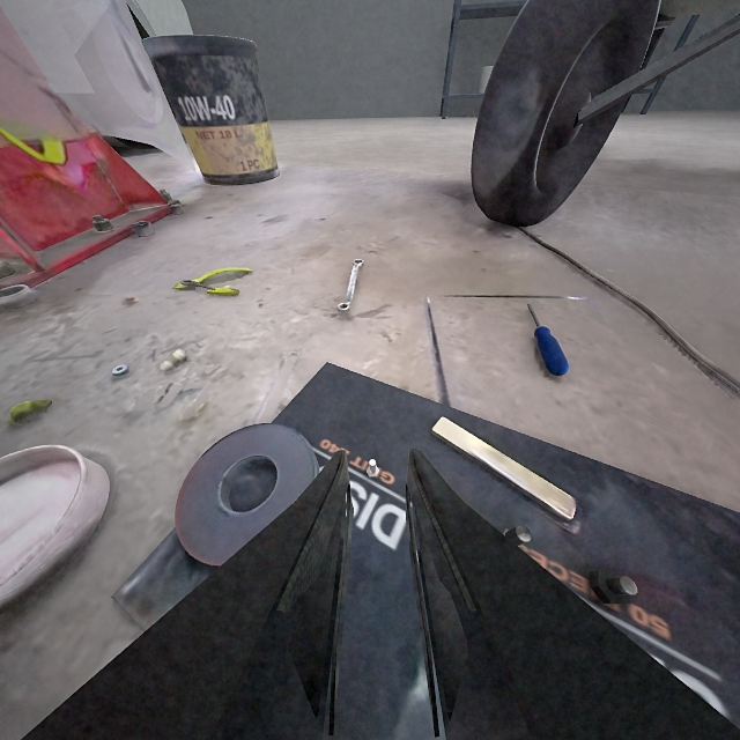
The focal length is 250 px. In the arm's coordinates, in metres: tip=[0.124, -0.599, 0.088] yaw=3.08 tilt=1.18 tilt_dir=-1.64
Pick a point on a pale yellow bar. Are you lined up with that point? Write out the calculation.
Pale yellow bar: at (554, 496)
Going straight down, the gripper lands at: (376, 527)
Error right in the image ≈ 0.125 m
Error up in the image ≈ 0.016 m
Image right, in the arm's axes = (cos(yaw), sin(yaw)) = (cos(3.08), sin(3.08)) = (-0.998, 0.062)
Image up, in the arm's axes = (-sin(yaw), cos(yaw)) = (-0.062, -0.998)
Move = error right × image right + error up × image up = 0.125 × (-0.998, 0.062) + 0.016 × (-0.062, -0.998) = (-0.126, -0.008) m
Goal = tip + move = (0.124, -0.599) + (-0.126, -0.008) = (-0.002, -0.607) m
Distance to move = √((-0.126)² + (-0.008)²) = 0.126 m
Lined up (within 0.02 m)? 0.126 ≥ 0.02, so no
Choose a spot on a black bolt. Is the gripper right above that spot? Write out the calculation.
Black bolt: at (605, 590)
Going straight down, the gripper lands at: (376, 527)
Error right in the image ≈ 0.126 m
Error up in the image ≈ -0.034 m
Image right, in the arm's axes = (cos(yaw), sin(yaw)) = (cos(3.08), sin(3.08)) = (-0.998, 0.062)
Image up, in the arm's axes = (-sin(yaw), cos(yaw)) = (-0.062, -0.998)
Move = error right × image right + error up × image up = 0.126 × (-0.998, 0.062) + (-0.034) × (-0.062, -0.998) = (-0.124, 0.042) m
Goal = tip + move = (0.124, -0.599) + (-0.124, 0.042) = (0.000, -0.557) m
Distance to move = √((-0.124)² + 0.042²) = 0.131 m
Lined up (within 0.02 m)? 0.131 ≥ 0.02, so no
